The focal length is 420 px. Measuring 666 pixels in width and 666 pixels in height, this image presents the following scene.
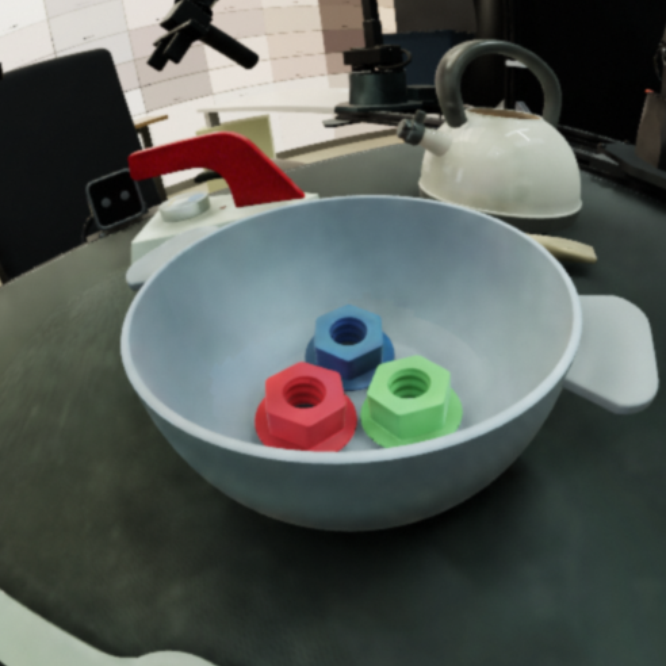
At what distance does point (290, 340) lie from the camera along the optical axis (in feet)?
0.537

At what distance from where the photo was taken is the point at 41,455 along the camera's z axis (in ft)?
0.435

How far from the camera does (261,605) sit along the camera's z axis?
0.290 ft

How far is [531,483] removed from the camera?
110 mm

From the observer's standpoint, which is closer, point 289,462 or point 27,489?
point 289,462

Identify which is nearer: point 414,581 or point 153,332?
point 414,581

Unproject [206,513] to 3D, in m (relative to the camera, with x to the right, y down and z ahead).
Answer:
(-0.038, 0.053, 0.112)

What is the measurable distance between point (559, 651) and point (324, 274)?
0.152 m

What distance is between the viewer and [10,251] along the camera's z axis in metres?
0.556

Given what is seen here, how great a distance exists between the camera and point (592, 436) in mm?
120

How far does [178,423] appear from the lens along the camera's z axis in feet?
0.225

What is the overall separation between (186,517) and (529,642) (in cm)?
10.2

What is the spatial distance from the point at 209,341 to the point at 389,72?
2.147ft

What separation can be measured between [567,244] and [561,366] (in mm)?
163

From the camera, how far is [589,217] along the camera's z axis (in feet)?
0.884

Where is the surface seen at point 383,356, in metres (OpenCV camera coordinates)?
(0.018, 0.008, 0.150)

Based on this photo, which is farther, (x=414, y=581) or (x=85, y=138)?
(x=85, y=138)
